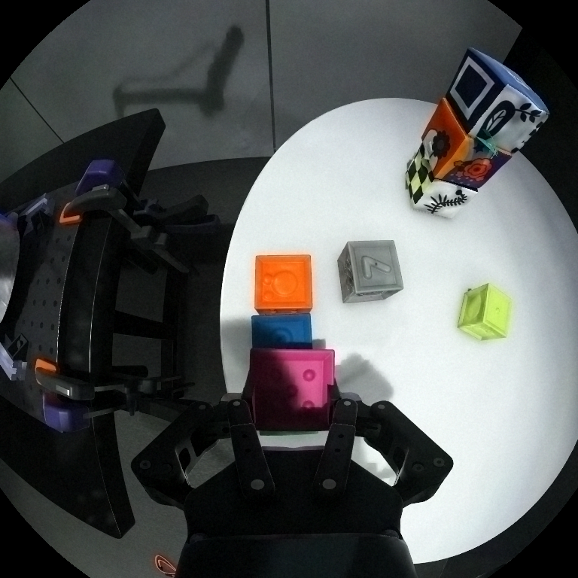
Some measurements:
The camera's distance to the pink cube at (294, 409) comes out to 5.5 inches.
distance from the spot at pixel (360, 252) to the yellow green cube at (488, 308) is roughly 7.1 inches
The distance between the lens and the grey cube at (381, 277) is 9.1 inches.
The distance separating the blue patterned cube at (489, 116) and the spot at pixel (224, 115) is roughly 43.9 inches.
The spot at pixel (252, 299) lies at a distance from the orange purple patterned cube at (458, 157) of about 11.2 inches.
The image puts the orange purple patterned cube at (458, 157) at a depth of 7.3 inches.
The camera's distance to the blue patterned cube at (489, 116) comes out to 4.9 inches.
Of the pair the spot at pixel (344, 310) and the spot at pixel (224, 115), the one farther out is the spot at pixel (224, 115).
